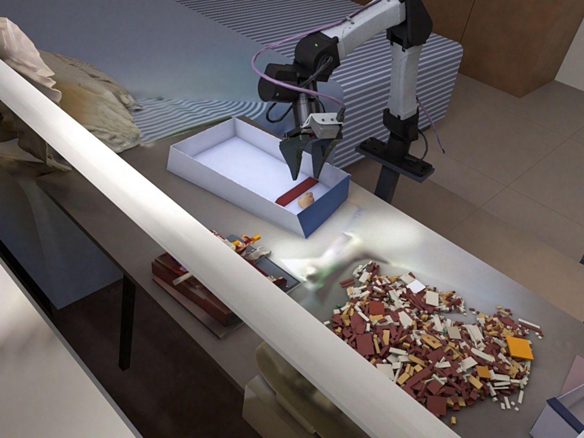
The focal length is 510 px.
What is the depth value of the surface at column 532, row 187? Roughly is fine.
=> 2.3m
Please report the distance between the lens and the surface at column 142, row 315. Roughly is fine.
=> 1.5m
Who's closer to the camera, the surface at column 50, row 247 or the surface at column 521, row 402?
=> The surface at column 521, row 402
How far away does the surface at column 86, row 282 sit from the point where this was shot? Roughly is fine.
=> 1.4m
